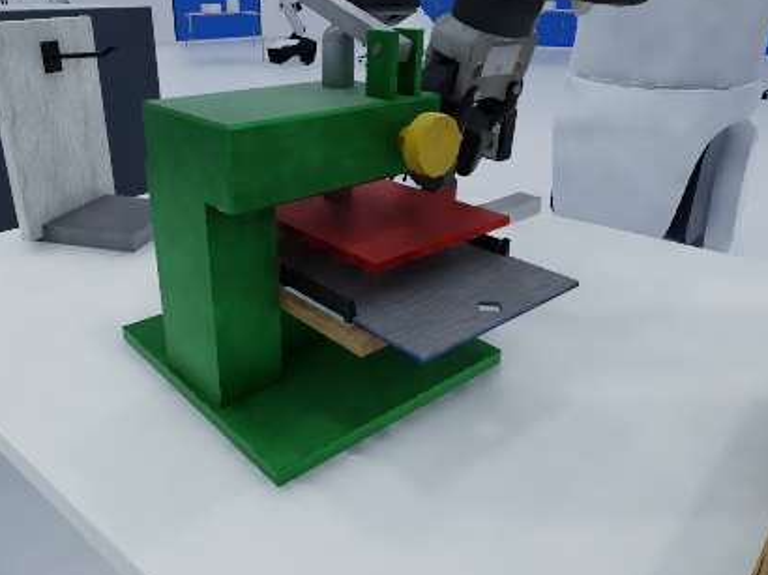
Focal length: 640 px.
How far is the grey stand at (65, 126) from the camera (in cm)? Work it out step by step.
Actual span ≈ 22.9 cm
Edges: (44, 18), (90, 246)
Span in the image = sqrt((90 - 44)^2 + (246 - 18)^2) = 233 px
Depth = focal length * actual span / span in the image = 640 * 22.9 / 233 = 62.9 cm
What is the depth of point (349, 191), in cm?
42.9
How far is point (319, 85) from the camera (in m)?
0.41
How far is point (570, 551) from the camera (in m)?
0.30
